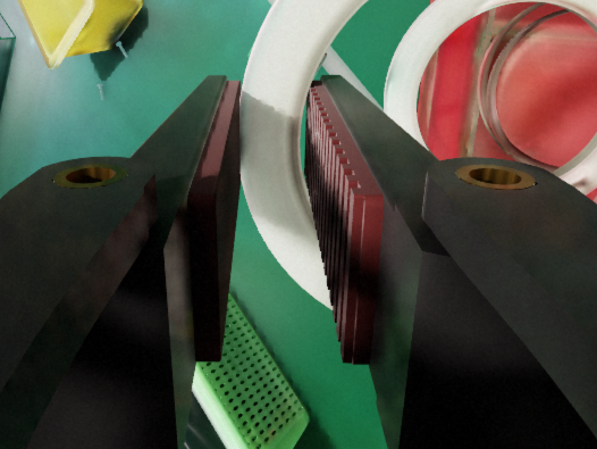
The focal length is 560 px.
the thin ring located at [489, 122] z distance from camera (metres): 0.27
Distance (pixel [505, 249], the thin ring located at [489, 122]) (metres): 0.26
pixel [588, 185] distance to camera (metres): 0.25
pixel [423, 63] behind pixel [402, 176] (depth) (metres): 0.17
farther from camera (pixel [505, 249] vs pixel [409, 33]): pixel [409, 33]
